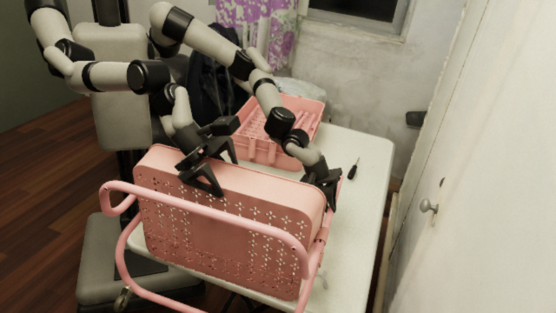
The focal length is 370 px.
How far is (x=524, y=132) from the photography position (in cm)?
47.1

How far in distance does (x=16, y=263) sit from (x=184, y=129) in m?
1.49

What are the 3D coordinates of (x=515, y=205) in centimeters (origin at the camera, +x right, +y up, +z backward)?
(28.9, -6.0, -44.6)

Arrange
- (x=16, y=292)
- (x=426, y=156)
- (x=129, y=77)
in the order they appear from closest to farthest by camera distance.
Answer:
(x=129, y=77)
(x=426, y=156)
(x=16, y=292)

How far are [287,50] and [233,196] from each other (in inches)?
62.95

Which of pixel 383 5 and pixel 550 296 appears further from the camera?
pixel 383 5

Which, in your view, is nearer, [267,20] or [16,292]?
[16,292]

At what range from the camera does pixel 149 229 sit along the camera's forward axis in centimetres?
83.7

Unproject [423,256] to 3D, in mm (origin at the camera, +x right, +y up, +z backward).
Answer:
(322, -222, -811)

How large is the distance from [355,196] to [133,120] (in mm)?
765

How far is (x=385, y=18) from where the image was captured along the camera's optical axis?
2028mm

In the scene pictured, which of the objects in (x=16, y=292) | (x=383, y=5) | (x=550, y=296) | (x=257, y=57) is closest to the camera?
(x=550, y=296)

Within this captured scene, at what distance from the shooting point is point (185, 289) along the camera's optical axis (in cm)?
149.6

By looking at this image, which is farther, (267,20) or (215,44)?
(267,20)

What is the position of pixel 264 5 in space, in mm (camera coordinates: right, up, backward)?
(-74, 825, -2005)

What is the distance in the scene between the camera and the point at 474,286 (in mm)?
505

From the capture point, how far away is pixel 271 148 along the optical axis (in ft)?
3.92

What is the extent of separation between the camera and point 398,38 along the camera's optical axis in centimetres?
203.2

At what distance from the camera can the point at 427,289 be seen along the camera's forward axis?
2.356 ft

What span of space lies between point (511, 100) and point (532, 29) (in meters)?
0.10

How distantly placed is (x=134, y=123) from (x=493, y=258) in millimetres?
1081

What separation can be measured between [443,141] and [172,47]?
89.8 cm

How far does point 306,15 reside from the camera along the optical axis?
2.15 m
